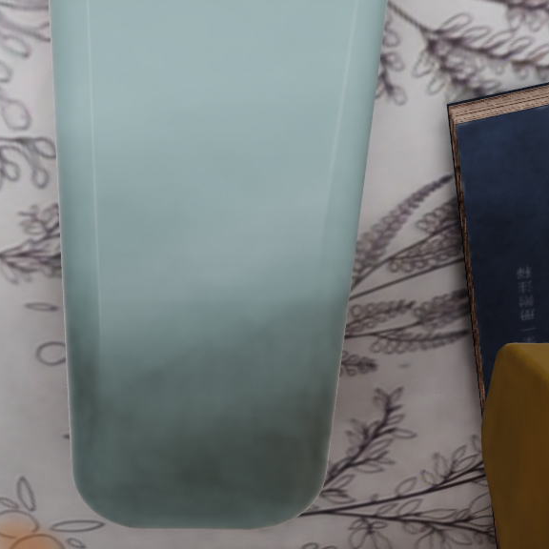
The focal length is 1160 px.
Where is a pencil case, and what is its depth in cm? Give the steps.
Pixel: (224, 348)
Opposite edges: (61, 264), (353, 264)
Size in the image = 353 - 61 = 292 px
True size ≈ 4.1 cm
Depth = focal length × true size / size in the image = 1160 × 4.1 / 292 = 16.3 cm
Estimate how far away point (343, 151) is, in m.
0.15
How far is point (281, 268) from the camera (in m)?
0.16
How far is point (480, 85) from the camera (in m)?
0.19
